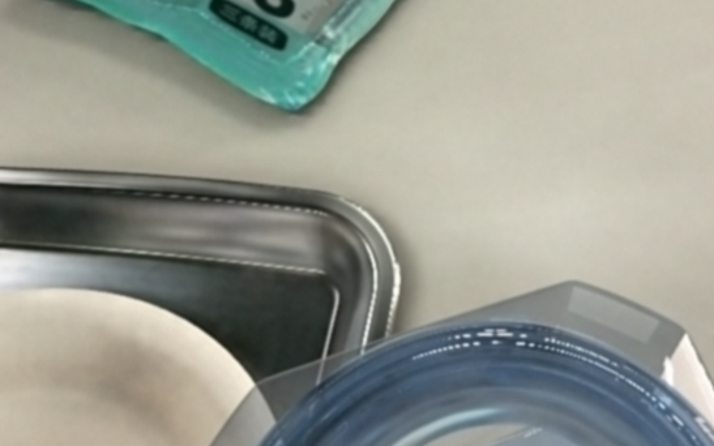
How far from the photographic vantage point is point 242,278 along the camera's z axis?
0.251 m

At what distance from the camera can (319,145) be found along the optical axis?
275 millimetres

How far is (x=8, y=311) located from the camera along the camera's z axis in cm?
24.1

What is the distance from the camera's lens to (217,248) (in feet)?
0.834

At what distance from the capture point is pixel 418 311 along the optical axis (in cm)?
23.1

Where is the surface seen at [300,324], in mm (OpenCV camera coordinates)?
(-16, 34, 237)

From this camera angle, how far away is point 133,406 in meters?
0.230

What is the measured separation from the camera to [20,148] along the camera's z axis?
30.3cm

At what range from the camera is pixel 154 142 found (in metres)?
0.292

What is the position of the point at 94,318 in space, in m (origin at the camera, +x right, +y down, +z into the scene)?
(-0.078, 0.030, 0.235)

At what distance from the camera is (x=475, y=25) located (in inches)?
11.48

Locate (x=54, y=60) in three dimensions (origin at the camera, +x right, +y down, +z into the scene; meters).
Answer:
(-0.124, -0.071, 0.326)

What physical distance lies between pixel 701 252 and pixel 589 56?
0.334 feet
